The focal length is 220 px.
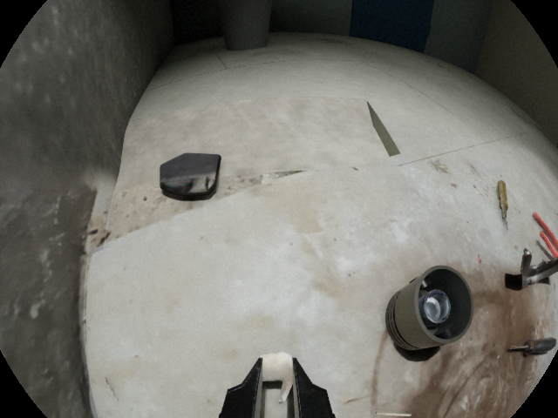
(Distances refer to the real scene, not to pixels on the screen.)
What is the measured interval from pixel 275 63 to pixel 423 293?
0.75 metres

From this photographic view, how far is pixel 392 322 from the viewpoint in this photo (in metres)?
0.14

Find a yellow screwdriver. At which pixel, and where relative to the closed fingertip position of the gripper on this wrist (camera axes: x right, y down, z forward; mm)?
(502, 198), offset (380, -100, 126)

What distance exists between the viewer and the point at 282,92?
0.43 m

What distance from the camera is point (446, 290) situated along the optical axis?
13.7 cm

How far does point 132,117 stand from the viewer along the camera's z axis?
1.347ft

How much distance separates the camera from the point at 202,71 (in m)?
0.60

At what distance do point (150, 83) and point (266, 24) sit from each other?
605 mm

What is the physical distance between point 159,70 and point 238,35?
397 mm

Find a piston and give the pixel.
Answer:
(445, 279)

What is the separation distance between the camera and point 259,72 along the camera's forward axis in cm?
54.2

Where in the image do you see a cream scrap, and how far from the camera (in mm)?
(280,370), 88 mm

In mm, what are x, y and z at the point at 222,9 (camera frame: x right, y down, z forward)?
(-252, -897, 645)

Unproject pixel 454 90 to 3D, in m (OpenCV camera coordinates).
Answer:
(0.804, -0.545, 0.644)

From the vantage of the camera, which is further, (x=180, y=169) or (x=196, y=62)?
(x=196, y=62)

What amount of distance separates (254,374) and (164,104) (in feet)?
1.84

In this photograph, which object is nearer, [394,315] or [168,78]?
[394,315]

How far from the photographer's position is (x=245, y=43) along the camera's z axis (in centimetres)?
79.1

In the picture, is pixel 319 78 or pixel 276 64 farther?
pixel 276 64

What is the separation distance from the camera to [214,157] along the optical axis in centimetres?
30.5
